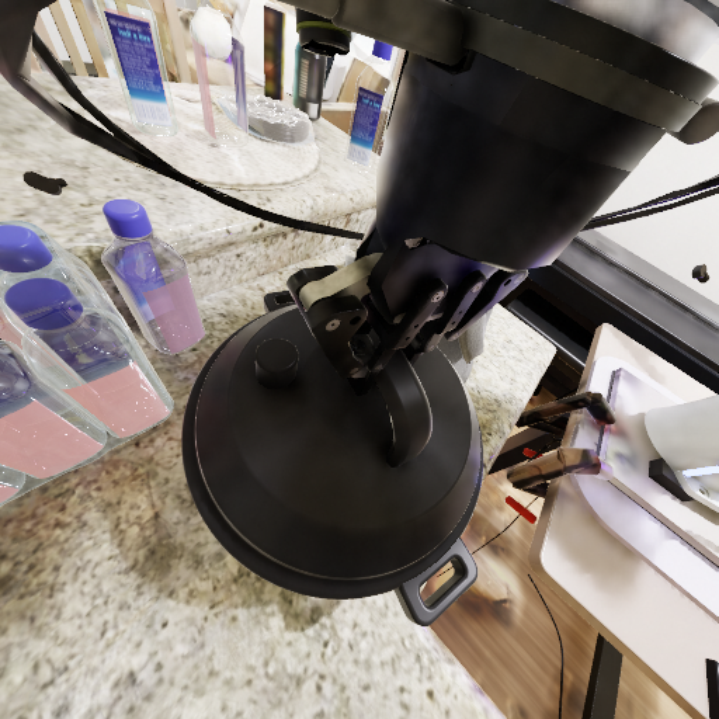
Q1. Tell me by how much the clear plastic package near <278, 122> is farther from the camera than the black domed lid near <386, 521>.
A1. 32.2cm

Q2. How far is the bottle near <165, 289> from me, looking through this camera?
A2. 28.7cm

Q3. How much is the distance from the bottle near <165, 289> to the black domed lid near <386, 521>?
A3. 30.0cm

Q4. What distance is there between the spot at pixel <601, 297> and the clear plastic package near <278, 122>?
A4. 126.4cm

